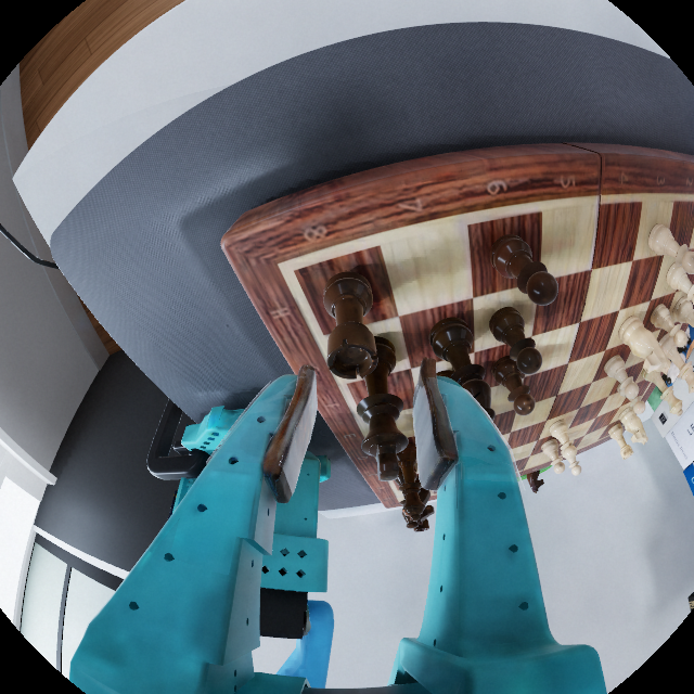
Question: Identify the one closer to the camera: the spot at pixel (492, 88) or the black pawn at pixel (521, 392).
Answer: The spot at pixel (492, 88)

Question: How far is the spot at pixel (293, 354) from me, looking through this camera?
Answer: Roughly 12.3 cm

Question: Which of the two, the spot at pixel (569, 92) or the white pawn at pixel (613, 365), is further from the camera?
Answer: The white pawn at pixel (613, 365)

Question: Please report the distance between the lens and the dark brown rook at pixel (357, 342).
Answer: Roughly 7.4 cm

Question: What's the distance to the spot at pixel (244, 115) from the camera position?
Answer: Roughly 8.2 cm

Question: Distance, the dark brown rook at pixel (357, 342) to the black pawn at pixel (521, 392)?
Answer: Roughly 8.8 cm

